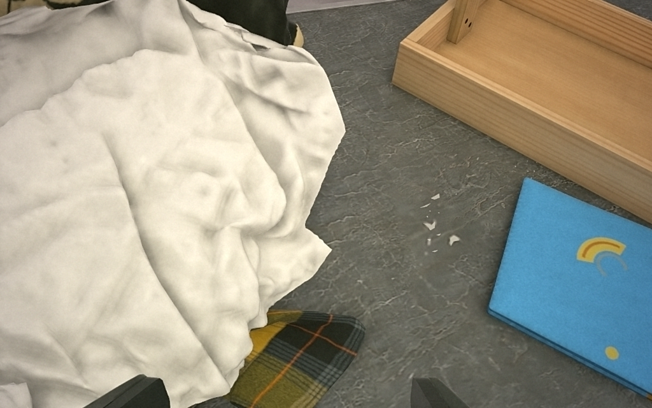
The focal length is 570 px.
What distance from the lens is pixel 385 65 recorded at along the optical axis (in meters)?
0.656

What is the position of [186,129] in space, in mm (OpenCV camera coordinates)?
(-98, -53, 403)

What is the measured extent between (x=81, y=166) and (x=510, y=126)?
0.404 meters

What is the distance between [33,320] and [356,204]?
0.294m

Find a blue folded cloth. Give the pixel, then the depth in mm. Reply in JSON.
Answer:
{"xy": [546, 282], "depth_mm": 478}

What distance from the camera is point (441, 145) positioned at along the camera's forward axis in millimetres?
587

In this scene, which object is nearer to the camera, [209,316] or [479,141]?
[209,316]

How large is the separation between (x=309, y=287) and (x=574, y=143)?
0.942 ft

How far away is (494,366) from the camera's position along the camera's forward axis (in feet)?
1.467

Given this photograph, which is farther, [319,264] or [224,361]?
[319,264]

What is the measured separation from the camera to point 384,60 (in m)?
0.661

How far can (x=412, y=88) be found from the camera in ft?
2.043

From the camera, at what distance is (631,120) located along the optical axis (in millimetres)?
617

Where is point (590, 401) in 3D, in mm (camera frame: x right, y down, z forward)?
(202, 151, 436)

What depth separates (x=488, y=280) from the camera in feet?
1.620

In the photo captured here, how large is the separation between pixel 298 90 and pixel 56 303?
217mm

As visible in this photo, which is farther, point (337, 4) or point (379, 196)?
point (337, 4)

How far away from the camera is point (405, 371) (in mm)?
439
